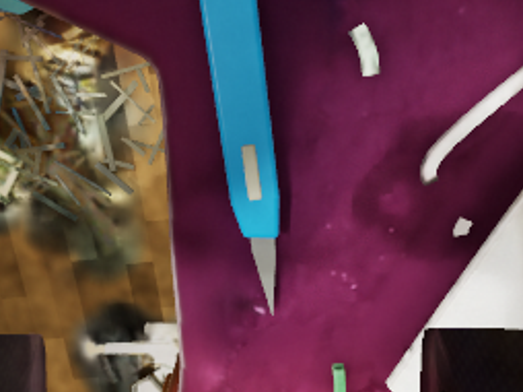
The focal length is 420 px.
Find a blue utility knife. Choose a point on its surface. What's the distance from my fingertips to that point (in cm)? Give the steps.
Where the fingertips would meet: pixel (237, 381), depth: about 7.0 cm
Blue utility knife: pixel (246, 133), depth: about 20.3 cm
Ahead = object depth - fingertip depth = 20.3 - 7.0 = 13.3 cm
Right of the fingertips: about 0.2 cm
Down from the fingertips: about -6.0 cm
Straight-line distance = sqrt(ahead^2 + right^2 + down^2) = sqrt(13.3^2 + 0.2^2 + (-6.0)^2) = 14.6 cm
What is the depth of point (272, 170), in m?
0.21
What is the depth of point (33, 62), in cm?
66.3
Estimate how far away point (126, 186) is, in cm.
69.8
